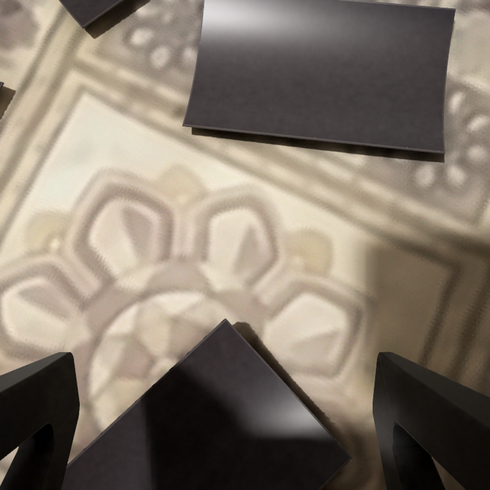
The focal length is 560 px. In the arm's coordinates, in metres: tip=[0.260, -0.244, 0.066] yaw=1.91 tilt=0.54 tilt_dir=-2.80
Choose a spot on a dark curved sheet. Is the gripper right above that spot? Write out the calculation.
Dark curved sheet: at (256, 51)
Spot straight below the gripper: (230, 368)
Gap right in the picture ≈ 0.007 m
Gap up in the picture ≈ 0.101 m
Picture right, in the arm's axes = (cos(yaw), sin(yaw)) = (cos(1.91), sin(1.91)) = (-0.333, 0.943)
Picture up, in the arm's axes = (-sin(yaw), cos(yaw)) = (-0.943, -0.333)
Move = gap right * picture right + gap up * picture up = 0.007 * (-0.333, 0.943) + 0.101 * (-0.943, -0.333) = (-0.098, -0.027) m
Target = tip + move = (0.260, -0.244) + (-0.098, -0.027) = (0.162, -0.271) m
Distance to move = sqrt((-0.098)^2 + (-0.027)^2) = 0.102 m
Lined up (within 0.02 m)? 0.102 >= 0.02, so no
